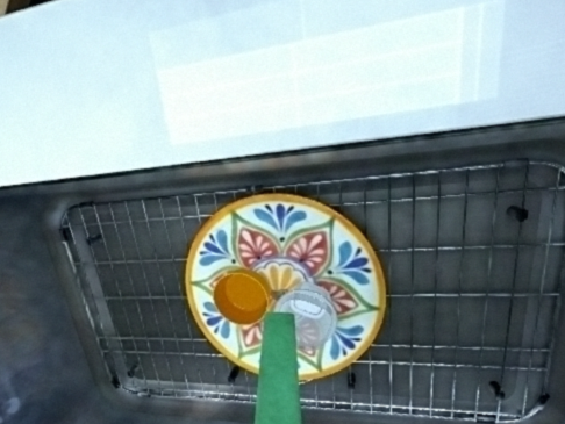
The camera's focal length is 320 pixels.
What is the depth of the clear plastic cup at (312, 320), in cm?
37.2
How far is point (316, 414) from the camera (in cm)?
50.3
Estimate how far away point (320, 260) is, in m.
0.401
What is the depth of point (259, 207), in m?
0.387
